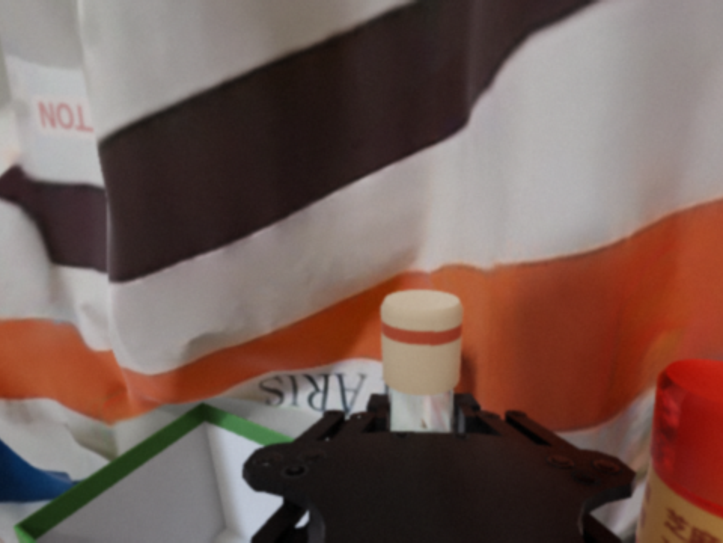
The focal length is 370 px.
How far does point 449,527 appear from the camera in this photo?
0.063m

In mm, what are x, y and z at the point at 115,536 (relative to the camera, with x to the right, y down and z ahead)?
(-174, 192, 286)

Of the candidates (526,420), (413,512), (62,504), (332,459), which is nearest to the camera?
(413,512)

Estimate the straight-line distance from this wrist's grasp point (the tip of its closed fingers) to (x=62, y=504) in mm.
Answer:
254

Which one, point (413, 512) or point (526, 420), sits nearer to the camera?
point (413, 512)

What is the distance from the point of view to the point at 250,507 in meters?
0.336

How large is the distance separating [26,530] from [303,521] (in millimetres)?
170

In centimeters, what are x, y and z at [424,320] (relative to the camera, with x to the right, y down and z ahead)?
(2.2, 1.7, 12.3)

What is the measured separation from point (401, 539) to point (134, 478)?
311mm

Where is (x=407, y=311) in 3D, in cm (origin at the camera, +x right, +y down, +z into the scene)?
(1.7, 1.5, 12.5)

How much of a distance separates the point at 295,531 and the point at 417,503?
0.044 metres

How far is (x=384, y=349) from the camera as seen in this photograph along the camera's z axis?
136 mm

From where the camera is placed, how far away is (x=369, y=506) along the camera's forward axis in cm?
7.0

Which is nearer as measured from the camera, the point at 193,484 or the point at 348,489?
the point at 348,489

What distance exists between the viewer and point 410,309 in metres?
0.125

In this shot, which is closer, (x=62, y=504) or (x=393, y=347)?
(x=393, y=347)

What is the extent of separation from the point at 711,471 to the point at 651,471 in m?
0.024

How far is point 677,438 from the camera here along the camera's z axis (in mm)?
97

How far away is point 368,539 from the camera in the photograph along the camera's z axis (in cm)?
6.1

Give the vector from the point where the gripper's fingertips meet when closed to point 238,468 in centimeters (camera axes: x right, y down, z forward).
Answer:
(-12.8, 11.1, 17.5)

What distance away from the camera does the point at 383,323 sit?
0.135 metres

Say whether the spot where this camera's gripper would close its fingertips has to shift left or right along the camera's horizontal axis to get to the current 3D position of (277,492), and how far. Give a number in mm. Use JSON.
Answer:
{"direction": "left", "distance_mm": 43}

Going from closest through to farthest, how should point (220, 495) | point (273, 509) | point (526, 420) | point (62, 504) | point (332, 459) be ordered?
1. point (332, 459)
2. point (526, 420)
3. point (62, 504)
4. point (273, 509)
5. point (220, 495)

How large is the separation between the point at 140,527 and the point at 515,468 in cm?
33.3

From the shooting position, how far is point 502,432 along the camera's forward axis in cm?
10.9

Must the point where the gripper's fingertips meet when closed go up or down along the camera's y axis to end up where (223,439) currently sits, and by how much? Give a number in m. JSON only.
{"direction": "down", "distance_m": 0.086}
